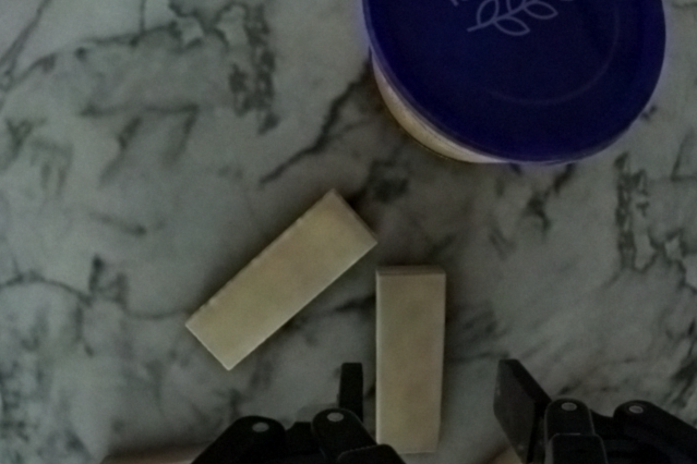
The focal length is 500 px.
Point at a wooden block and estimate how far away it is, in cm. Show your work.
Position in the image: (411, 382)
Edge pixels: (376, 358), (443, 358)
Apparent size = 443 - 376 = 67 px
Physical size ≈ 2.6 cm
Distance = focal length * physical size / apparent size = 500 * 2.6 / 67 = 19.4 cm
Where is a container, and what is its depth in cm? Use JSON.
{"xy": [529, 17], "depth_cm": 11.8}
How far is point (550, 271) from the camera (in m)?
0.20
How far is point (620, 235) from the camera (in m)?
0.19
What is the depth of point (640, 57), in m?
0.12
